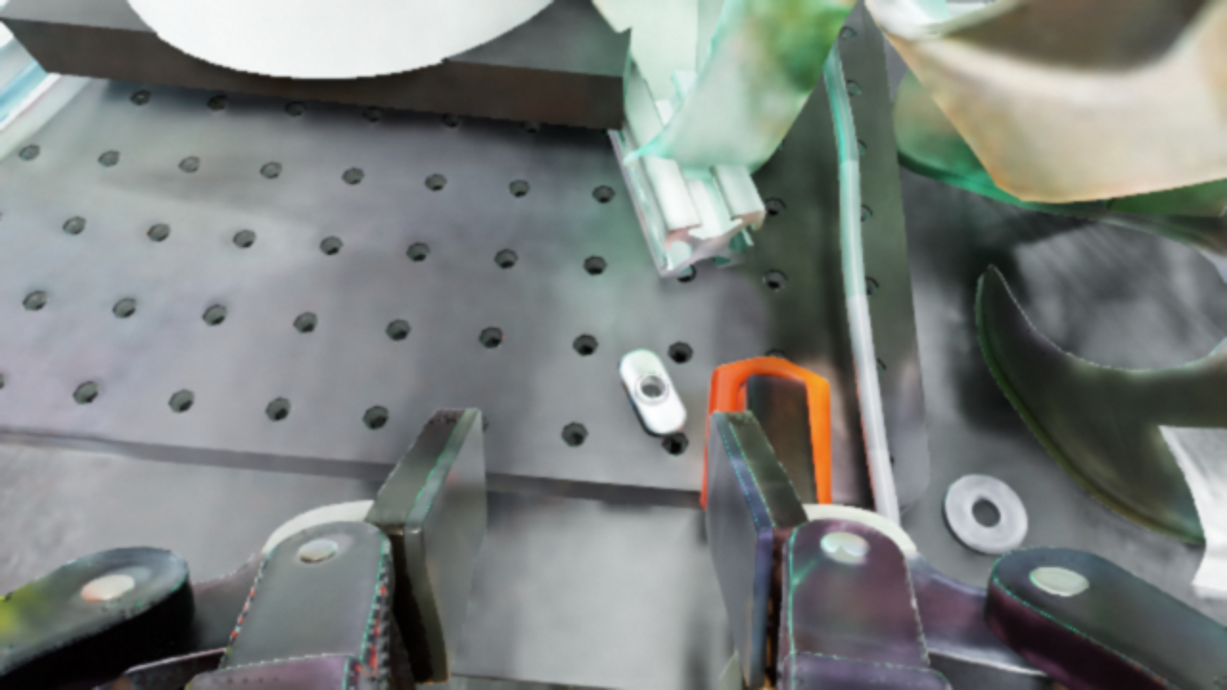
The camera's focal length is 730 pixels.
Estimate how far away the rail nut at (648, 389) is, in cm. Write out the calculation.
True span ≈ 2.5 cm
Opposite edges: (630, 352), (671, 434)
Apparent span = √((671 - 630)² + (434 - 352)²) = 92 px
Distance from the camera = focal length · true span / apparent span = 730 · 2.5 / 92 = 19.8 cm
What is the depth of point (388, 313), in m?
0.200
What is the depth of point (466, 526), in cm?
10.6
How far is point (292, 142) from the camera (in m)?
0.228
